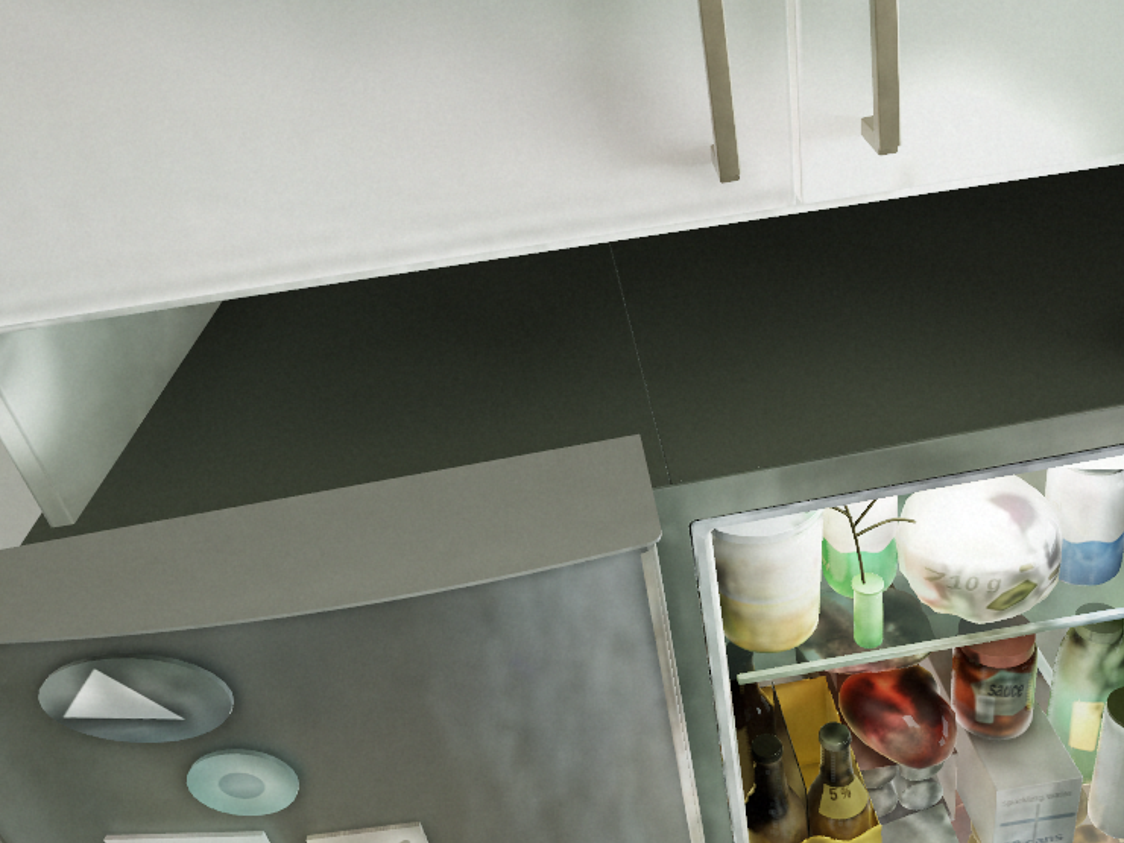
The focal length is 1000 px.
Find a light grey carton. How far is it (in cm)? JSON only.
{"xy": [1036, 778], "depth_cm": 94.9}
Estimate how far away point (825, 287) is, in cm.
76.4
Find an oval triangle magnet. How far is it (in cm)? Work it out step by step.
Position in the image: (199, 697)
Edges: (37, 697), (233, 697)
Size in pixels = 233 - 37 = 196 px
True size ≈ 9.9 cm
Distance = focal length · true size / size in pixels = 1000 · 9.9 / 196 = 50.5 cm
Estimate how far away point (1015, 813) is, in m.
0.963
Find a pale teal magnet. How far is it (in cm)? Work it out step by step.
Position in the image: (258, 787)
Edges: (186, 782), (298, 782)
Size in pixels = 298 - 186 = 112 px
True size ≈ 5.9 cm
Distance = focal length · true size / size in pixels = 1000 · 5.9 / 112 = 52.7 cm
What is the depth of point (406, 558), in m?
0.479
